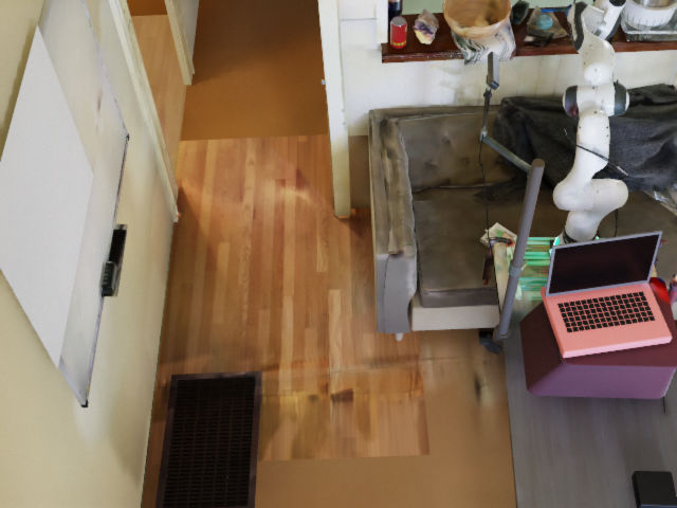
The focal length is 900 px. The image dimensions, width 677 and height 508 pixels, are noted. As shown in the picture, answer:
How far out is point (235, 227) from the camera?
14.960 feet

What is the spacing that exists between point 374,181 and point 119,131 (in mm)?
1064

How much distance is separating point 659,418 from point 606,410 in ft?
0.574

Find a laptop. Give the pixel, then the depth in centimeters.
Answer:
(608, 311), 299.9 centimeters

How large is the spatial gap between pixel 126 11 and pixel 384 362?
188.6 cm

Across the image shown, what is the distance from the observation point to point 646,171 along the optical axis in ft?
12.820

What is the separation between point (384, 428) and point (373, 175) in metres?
1.084

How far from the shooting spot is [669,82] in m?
3.950

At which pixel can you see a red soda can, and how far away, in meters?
(396, 33), 3.649 meters

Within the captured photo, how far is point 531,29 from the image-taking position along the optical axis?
3.746 m

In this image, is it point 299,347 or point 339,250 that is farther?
point 339,250

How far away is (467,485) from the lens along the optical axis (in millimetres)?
3688

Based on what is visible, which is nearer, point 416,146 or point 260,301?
point 416,146

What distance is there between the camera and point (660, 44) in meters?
3.684

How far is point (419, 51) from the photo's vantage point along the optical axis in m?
3.703

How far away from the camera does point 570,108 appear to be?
10.141ft

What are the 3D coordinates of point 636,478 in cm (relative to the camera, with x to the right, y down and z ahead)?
(94.8, 71.5, 285.8)

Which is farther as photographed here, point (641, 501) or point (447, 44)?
point (447, 44)

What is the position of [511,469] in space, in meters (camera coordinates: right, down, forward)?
(0.717, 0.892, 3.722)
